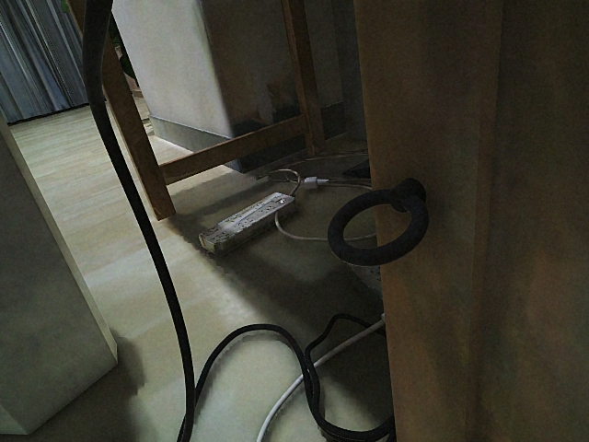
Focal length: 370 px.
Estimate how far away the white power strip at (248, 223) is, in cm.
75.1
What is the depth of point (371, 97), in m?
0.161
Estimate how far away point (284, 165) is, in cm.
105.5
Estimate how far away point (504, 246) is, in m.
0.142
